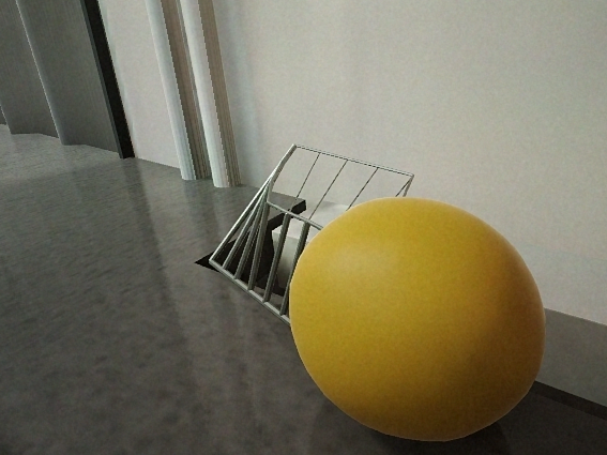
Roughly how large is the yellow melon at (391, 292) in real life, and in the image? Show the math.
True size ≈ 7.0 cm
Endpoints: (325, 226), (509, 410)
Size in pixels = √((509 - 325)² + (410 - 226)²) = 260 px
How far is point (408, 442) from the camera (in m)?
0.136
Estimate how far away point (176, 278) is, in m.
0.233
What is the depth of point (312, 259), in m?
0.126
